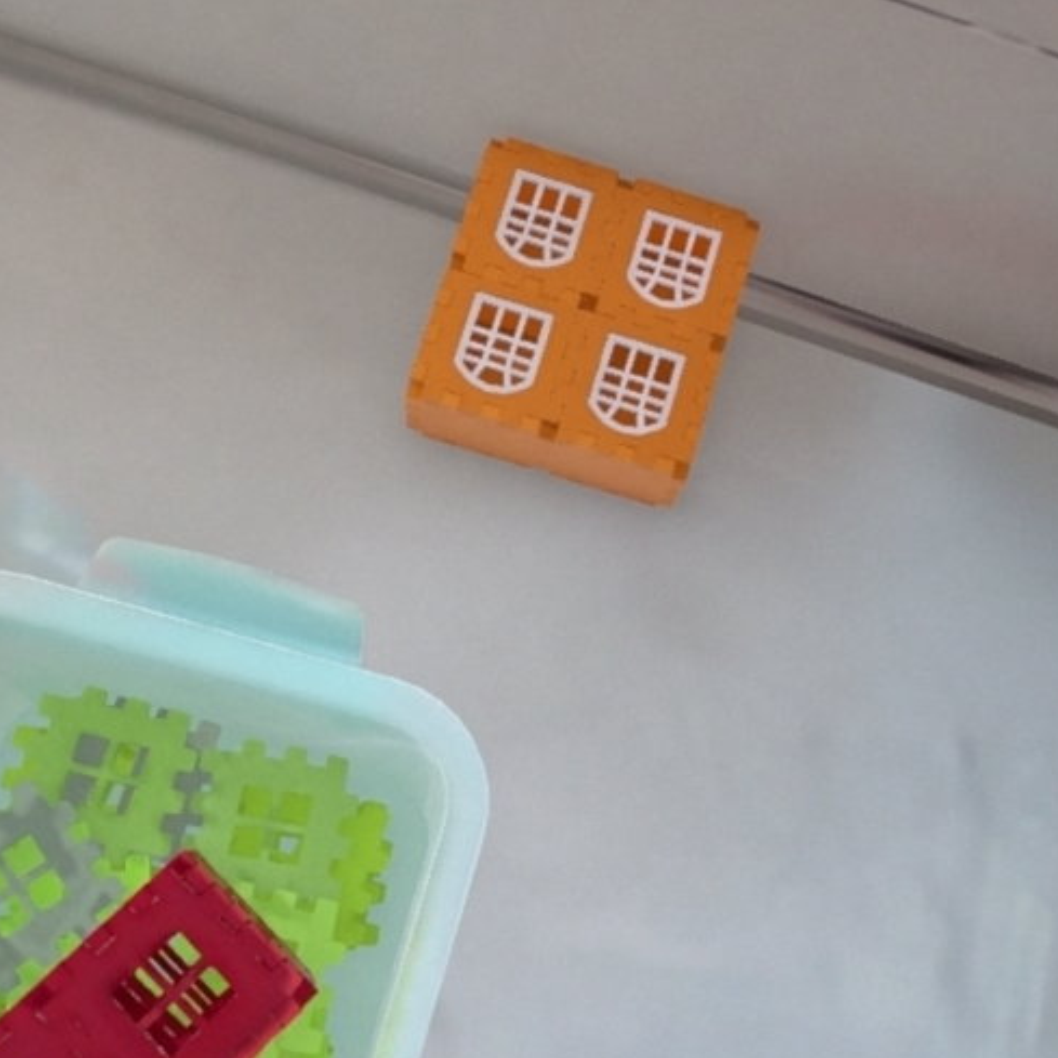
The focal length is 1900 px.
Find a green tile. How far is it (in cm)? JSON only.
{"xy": [135, 725], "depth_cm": 60.7}
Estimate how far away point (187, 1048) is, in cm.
49.3
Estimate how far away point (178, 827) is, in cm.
60.7
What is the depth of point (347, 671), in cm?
54.1
